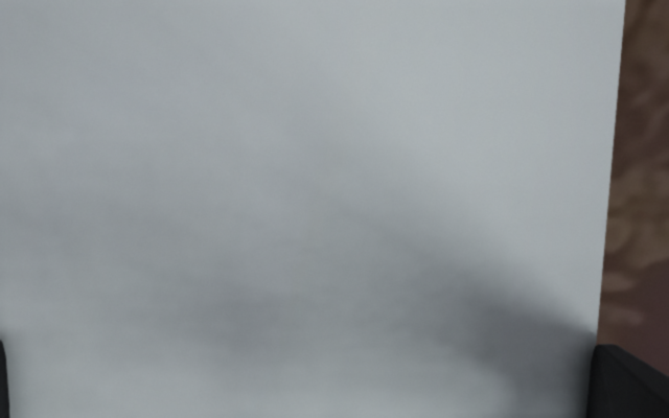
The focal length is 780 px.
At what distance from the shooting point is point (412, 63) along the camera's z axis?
104mm

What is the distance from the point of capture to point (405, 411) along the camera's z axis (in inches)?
4.53

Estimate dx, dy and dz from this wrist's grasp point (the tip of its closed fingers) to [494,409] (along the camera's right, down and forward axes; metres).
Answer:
(0.029, 0.005, 0.000)

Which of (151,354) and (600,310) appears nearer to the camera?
(151,354)

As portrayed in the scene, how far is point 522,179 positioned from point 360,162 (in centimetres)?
2.3

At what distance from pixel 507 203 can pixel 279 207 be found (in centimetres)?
3.2

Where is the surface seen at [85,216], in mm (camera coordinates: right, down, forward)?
(-35, 1, 108)

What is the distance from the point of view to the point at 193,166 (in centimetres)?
10.7

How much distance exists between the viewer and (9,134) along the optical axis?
105 mm

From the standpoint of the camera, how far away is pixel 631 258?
198 mm

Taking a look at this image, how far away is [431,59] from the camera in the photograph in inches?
4.10

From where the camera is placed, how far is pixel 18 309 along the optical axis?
0.111 metres

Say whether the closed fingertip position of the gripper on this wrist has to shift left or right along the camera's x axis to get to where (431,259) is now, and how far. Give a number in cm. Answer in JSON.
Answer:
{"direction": "right", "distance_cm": 1.9}

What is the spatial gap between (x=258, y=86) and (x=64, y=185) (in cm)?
3.0

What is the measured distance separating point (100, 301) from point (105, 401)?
1.5 centimetres

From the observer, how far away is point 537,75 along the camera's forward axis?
0.105 metres

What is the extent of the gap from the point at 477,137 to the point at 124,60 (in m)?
0.049

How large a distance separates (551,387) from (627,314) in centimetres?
9.7

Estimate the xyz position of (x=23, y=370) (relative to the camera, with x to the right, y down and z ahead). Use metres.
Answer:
(-0.045, 0.023, 0.113)

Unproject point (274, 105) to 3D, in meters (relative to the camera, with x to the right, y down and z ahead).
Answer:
(-0.008, -0.014, 0.105)

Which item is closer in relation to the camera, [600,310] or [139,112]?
[139,112]

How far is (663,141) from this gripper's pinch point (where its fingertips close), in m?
0.124

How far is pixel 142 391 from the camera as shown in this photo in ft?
0.373
